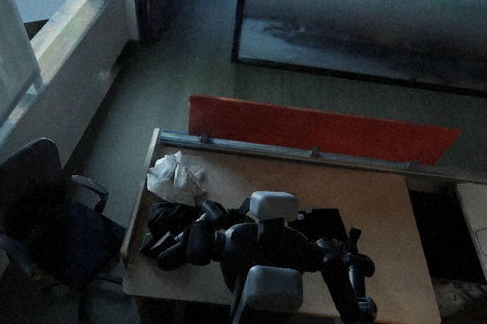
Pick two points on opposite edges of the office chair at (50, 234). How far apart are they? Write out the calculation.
Real span ≈ 56.6 cm
Edges: (19, 266), (101, 185)
Span in the image = sqrt((101 - 19)^2 + (266 - 185)^2) = 115 px
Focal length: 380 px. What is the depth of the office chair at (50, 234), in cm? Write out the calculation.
Depth = focal length * real span / span in the image = 380 * 56.6 / 115 = 187.0 cm
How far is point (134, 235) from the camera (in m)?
1.919
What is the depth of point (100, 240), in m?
2.074
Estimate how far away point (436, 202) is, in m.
2.403
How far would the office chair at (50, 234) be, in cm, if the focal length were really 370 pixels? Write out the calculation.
Depth = focal length * real span / span in the image = 370 * 56.6 / 115 = 182.1 cm
